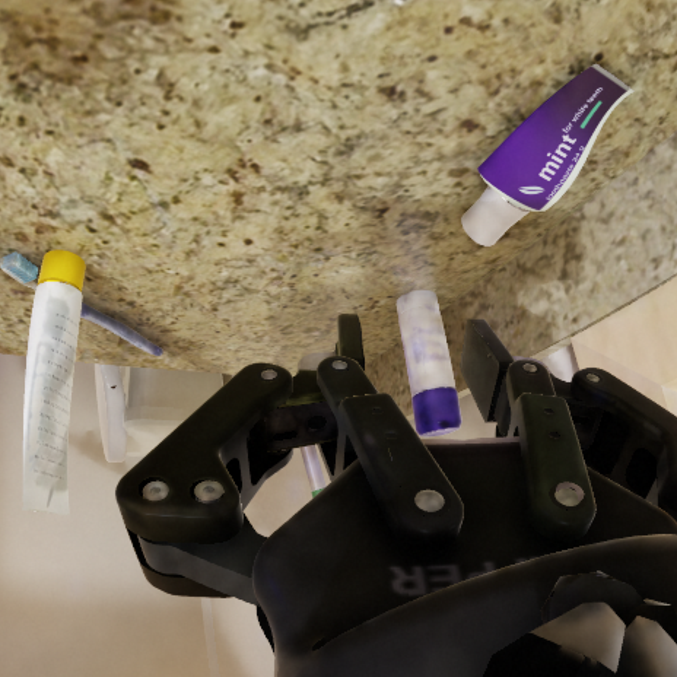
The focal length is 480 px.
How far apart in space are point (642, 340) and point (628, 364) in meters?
0.02

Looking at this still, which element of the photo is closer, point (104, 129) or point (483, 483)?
point (483, 483)

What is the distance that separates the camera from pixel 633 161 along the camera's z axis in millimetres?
247

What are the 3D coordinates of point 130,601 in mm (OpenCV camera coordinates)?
(-656, 846, 1260)

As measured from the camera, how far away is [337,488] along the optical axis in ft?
0.28

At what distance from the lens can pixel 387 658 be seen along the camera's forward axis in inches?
1.51

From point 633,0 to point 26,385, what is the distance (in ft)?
1.18

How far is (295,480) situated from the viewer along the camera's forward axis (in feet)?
2.41

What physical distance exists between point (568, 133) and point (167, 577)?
25.0cm

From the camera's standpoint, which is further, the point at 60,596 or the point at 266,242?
the point at 60,596

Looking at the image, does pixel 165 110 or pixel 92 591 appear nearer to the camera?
pixel 165 110

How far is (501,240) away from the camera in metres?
0.32

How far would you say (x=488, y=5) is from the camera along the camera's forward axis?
0.500 feet

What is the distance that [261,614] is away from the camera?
7.4 cm

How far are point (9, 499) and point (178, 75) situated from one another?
1551 millimetres

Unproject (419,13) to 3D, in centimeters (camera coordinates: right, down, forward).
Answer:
(3.2, -12.8, 15.6)

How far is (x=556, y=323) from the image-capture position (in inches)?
12.16
